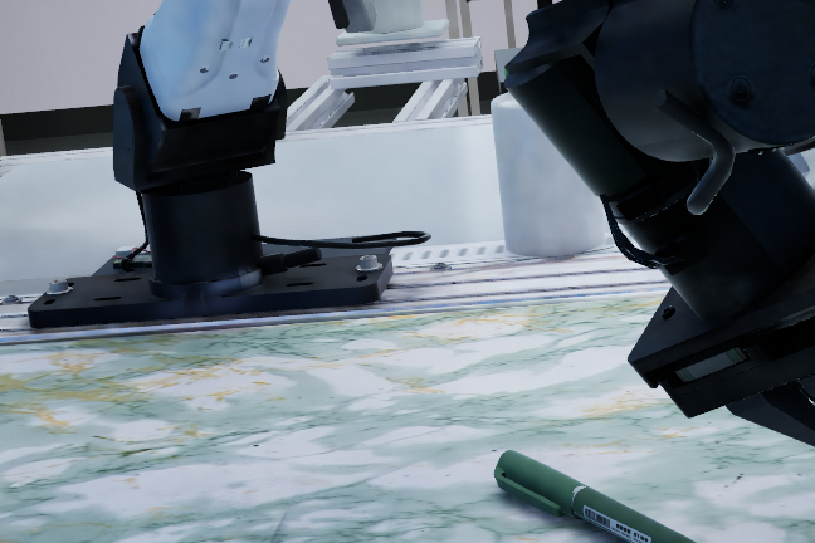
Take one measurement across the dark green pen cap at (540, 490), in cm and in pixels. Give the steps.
Physical size ≈ 1.7 cm
Endpoints: (532, 506), (552, 467)
Size in the image = √((552 − 532)² + (506 − 467)²) = 44 px
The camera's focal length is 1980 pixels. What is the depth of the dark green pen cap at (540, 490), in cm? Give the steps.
Distance from the camera = focal length × physical size / size in the image = 1980 × 1.7 / 44 = 76.5 cm
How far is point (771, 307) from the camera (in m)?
0.636
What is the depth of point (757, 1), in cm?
55.9
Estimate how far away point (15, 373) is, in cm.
103.0
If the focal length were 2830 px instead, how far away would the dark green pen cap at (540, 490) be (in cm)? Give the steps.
Distance from the camera = focal length × physical size / size in the image = 2830 × 1.7 / 44 = 109.3 cm
